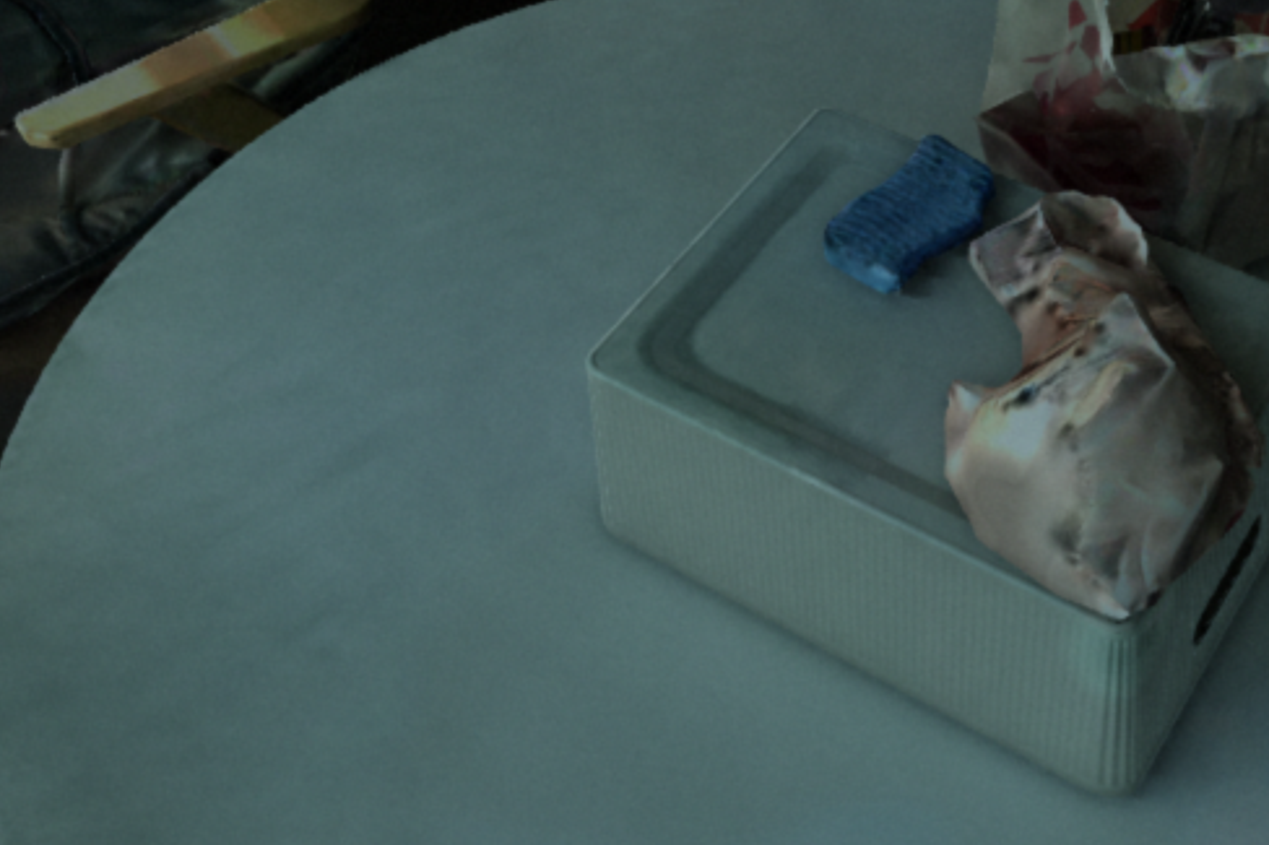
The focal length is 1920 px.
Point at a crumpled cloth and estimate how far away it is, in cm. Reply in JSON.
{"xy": [1158, 456], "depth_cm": 98.7}
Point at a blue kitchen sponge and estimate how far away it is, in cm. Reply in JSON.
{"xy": [934, 185], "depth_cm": 119.9}
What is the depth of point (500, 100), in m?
1.53
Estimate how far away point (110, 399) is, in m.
1.32
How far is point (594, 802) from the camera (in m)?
1.09
